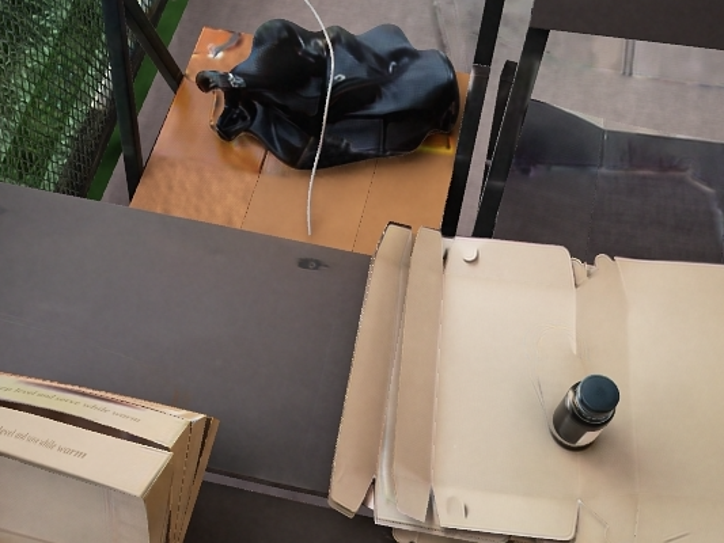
the dark bottle at [569, 422] distance from lens ... 68.6cm
range to the cardboard box at [338, 507] ... 67.2cm
estimated depth of the spot at pixel [702, 497] ... 69.4cm
line length the dark bottle at [569, 422] to the cardboard box at [338, 507] ... 20.0cm
depth separation the spot at pixel [154, 284] to the spot at pixel [582, 239] ... 32.1cm
est. distance the spot at pixel [702, 497] to the spot at pixel [215, 454] ... 41.1cm
the spot at pixel [215, 454] depth from viewpoint ... 73.1cm
depth reading for the spot at pixel [86, 220] ... 84.0cm
